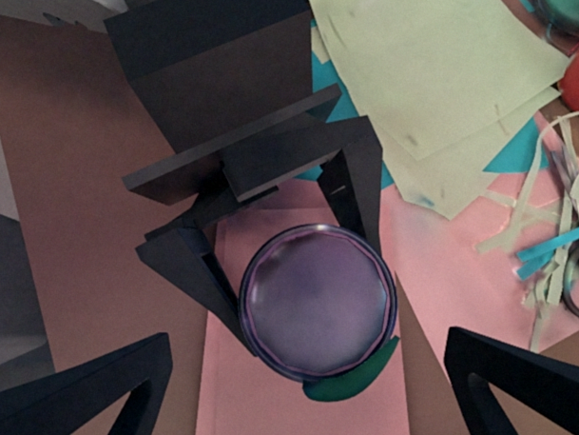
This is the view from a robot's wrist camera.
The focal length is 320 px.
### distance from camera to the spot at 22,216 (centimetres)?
Approximately 26.8 cm

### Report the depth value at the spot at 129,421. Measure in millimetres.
Approximately 84 mm

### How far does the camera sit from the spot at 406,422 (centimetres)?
Approximately 20.1 cm

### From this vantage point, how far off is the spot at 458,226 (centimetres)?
Approximately 25.0 cm

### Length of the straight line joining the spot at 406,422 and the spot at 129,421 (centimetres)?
Approximately 18.6 cm

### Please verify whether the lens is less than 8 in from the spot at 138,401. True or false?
True

